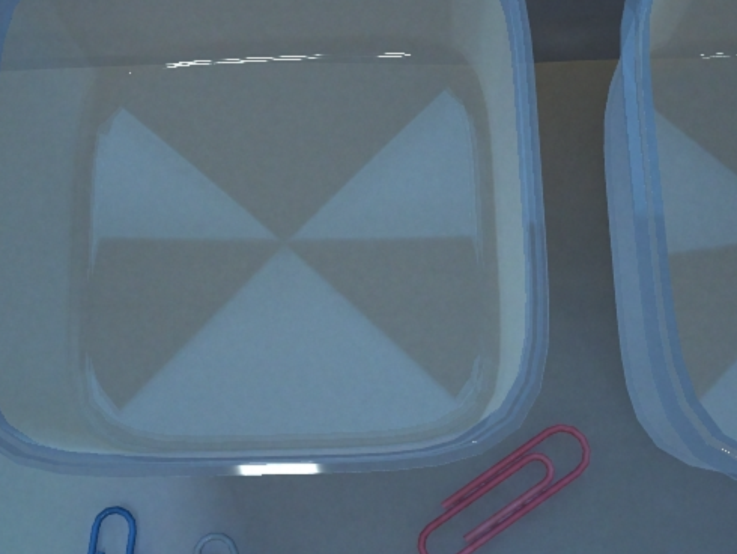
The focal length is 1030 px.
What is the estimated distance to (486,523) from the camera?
0.517ft

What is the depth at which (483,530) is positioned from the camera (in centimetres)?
15.8

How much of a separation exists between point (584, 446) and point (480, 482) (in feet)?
0.056

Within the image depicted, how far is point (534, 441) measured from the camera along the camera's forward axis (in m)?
0.160

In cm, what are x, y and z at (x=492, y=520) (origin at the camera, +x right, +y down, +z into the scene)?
(1.9, 3.7, 15.8)

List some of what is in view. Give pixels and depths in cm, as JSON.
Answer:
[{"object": "pink paper clip", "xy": [492, 468], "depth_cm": 15.9}, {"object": "blue paper clip", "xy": [94, 538], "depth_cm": 16.0}, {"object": "clear container", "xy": [232, 276], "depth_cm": 16.8}]

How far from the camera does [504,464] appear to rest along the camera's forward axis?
15.9 cm

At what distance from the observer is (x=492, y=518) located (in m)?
0.158

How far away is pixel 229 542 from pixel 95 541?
2.1cm

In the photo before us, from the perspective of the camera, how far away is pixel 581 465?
0.159 meters

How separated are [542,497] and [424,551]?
20 millimetres

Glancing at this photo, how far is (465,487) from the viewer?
0.159m

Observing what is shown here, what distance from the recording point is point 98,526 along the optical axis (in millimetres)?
161

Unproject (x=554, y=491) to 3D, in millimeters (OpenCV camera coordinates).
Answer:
(28, 33, 158)
